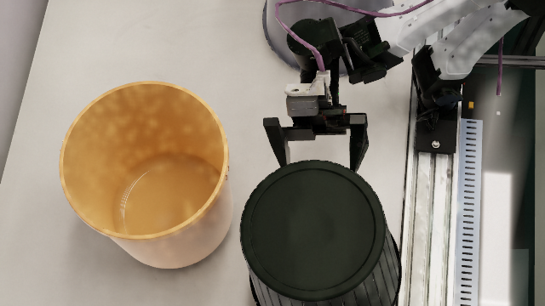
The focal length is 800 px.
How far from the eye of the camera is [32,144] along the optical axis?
1.443 metres

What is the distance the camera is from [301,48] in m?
1.094

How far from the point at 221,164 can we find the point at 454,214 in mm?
405

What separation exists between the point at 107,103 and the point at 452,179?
0.602 m

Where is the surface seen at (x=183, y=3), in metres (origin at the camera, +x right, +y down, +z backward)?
(-0.171, -0.288, -1.535)

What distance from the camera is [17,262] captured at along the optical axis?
4.476ft

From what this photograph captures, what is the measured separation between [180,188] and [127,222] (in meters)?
0.109

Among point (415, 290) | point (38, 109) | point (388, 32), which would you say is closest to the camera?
point (388, 32)

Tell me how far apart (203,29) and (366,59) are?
0.474m

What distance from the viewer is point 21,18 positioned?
5.129 ft

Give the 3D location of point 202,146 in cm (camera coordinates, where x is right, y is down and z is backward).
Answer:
(-11.8, -1.1, -133.9)

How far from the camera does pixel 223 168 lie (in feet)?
3.675

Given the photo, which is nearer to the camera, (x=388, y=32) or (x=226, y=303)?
(x=388, y=32)

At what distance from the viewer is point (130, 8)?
5.042 ft

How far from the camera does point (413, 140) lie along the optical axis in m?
1.409

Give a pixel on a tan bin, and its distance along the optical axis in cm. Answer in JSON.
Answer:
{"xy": [157, 201], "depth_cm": 138.6}

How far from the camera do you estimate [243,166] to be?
4.618ft

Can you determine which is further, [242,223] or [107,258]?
[107,258]
